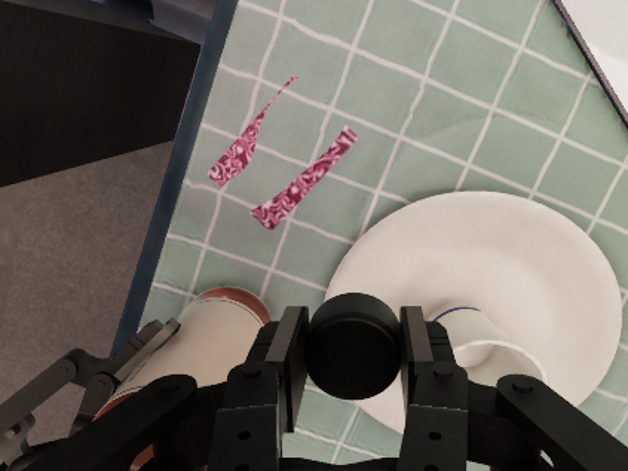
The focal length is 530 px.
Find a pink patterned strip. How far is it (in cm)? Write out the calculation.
Location: (324, 165)
Edges: (259, 221), (356, 134)
Span in the image = sqrt((356 - 259)**2 + (221 - 134)**2) = 130 px
True span ~ 8.6 cm
Distance from the camera = focal length * true span / span in the image = 530 * 8.6 / 130 = 35.1 cm
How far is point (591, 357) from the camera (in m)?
0.373
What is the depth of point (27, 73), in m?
0.396
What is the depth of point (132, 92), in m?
0.582
